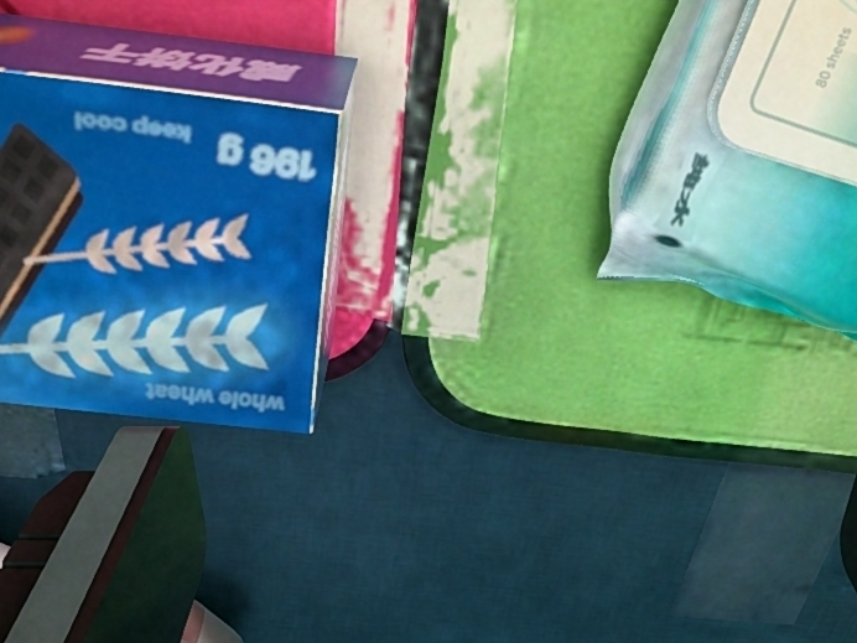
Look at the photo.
**Question:** Along the approach direction, how far is the point at (198,284) past the fingertips in centimeters? Roughly is fine.
**Answer:** 11

**Question:** how far till the fingertips are even with the point at (244,270)
Use centimeters. Roughly is fine.
**Answer:** 11

**Question:** Please report the left/right offset of the point at (198,284) from the gripper. Use centimeters. Roughly is fine.
**Answer:** left 7

**Question:** If I wanted my jaws lined up with the point at (244,270), how far would I slide sideways in centimeters? Roughly is fine.
**Answer:** left 6

